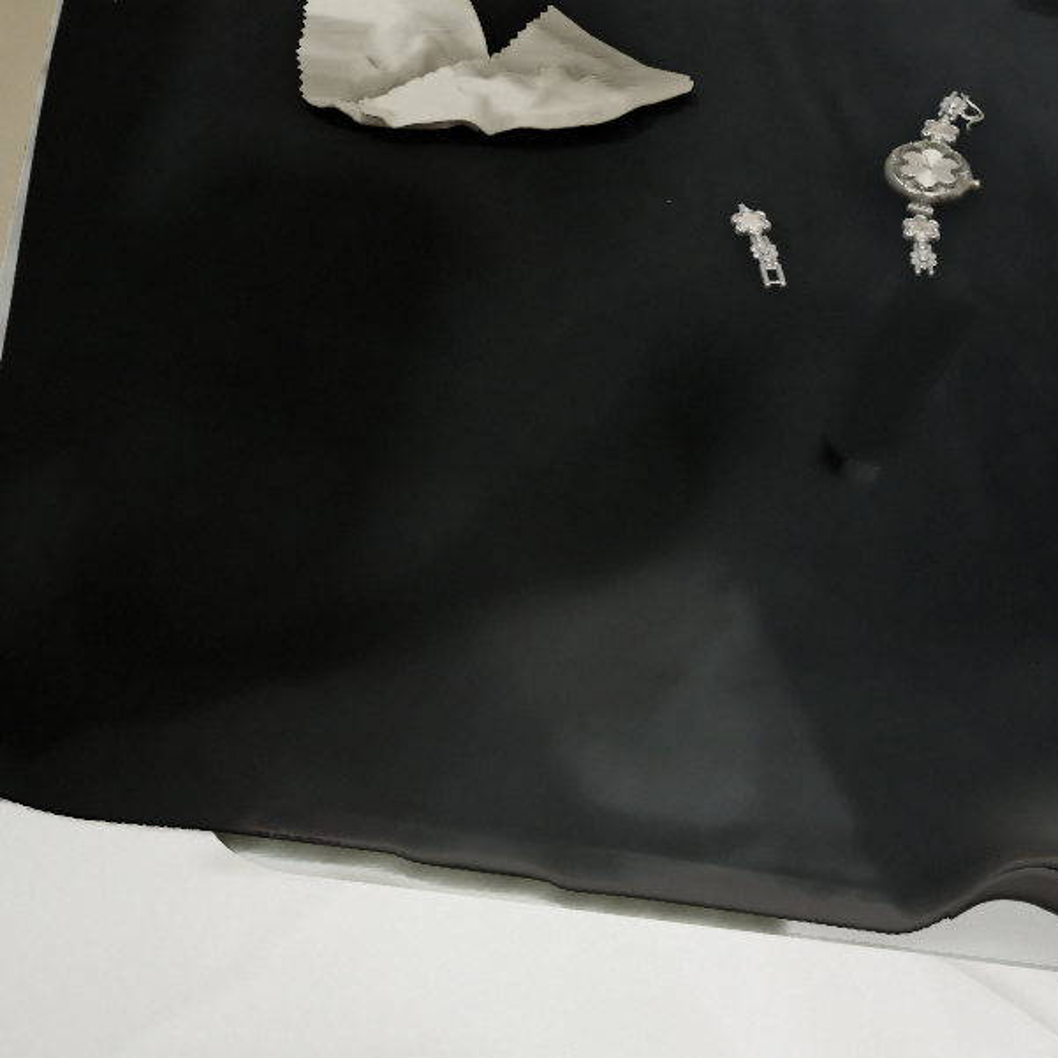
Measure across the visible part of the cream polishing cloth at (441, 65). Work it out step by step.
Physical size ≈ 13.0 cm
Endpoints: (298, 56), (693, 81)
Size in the image = sqrt((693 - 298)^2 + (81 - 56)^2) = 396 px
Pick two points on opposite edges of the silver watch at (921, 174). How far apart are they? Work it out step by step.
Physical size ≈ 2.8 cm
Endpoints: (888, 156), (962, 197)
Size in the image = sqrt((962 - 888)^2 + (197 - 156)^2) = 85 px
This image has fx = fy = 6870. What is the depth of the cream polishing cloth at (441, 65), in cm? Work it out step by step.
Distance = focal length * physical size / size in the image = 6870 * 13.0 / 396 = 225.5 cm
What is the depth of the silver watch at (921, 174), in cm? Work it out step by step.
Distance = focal length * physical size / size in the image = 6870 * 2.8 / 85 = 226.3 cm
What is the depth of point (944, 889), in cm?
201.3
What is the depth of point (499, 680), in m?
2.06
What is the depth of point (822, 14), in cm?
230.4
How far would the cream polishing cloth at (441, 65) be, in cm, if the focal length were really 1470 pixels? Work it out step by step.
Distance = focal length * physical size / size in the image = 1470 * 13.0 / 396 = 48.3 cm
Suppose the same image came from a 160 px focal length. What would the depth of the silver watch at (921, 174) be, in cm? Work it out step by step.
Distance = focal length * physical size / size in the image = 160 * 2.8 / 85 = 5.3 cm
